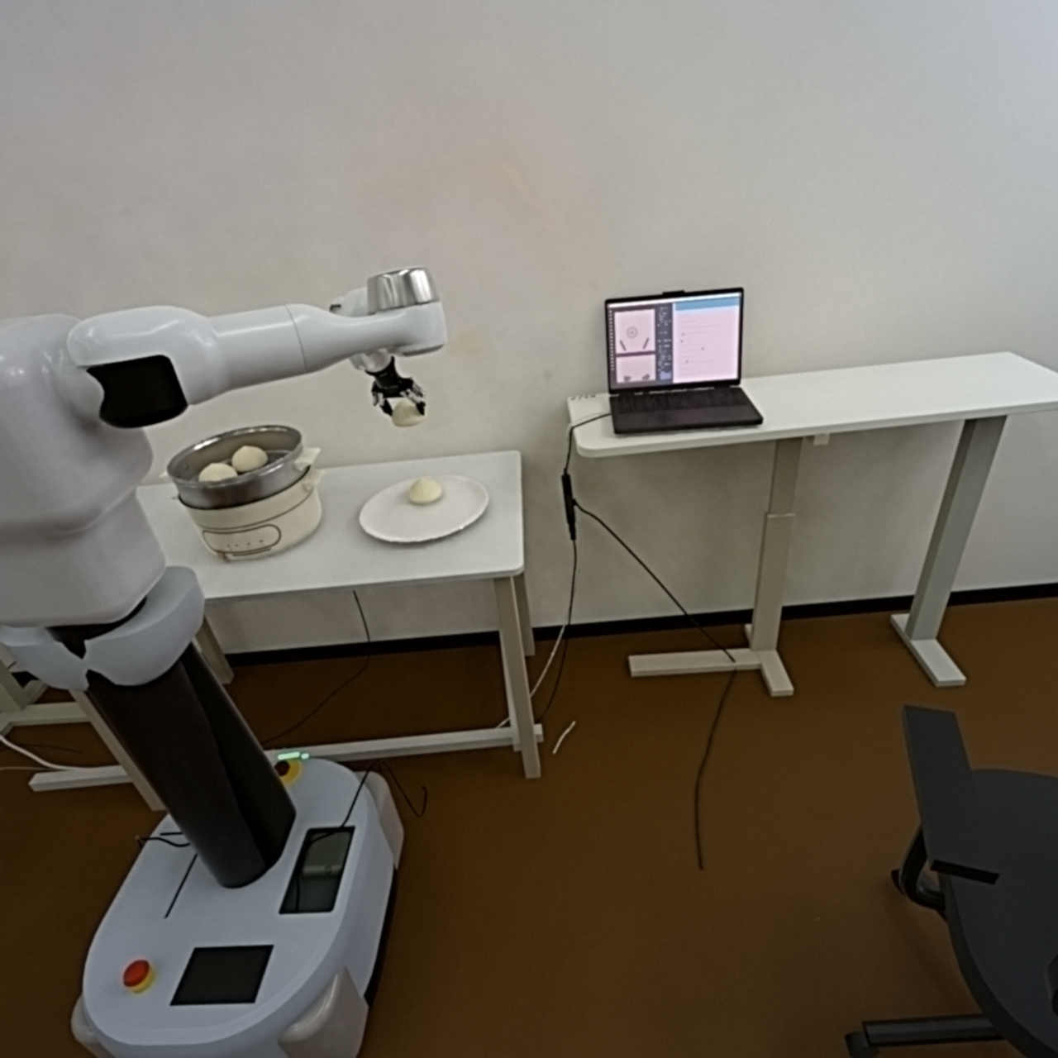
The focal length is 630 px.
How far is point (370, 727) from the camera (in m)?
1.968
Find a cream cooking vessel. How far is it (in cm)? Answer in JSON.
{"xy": [283, 505], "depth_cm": 143.1}
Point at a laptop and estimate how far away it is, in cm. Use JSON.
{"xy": [693, 335], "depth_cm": 161.0}
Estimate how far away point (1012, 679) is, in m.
1.872
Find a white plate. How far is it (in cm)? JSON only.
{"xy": [450, 517], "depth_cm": 152.4}
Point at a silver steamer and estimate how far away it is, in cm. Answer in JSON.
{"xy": [273, 437], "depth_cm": 159.9}
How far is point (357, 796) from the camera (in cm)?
136.0
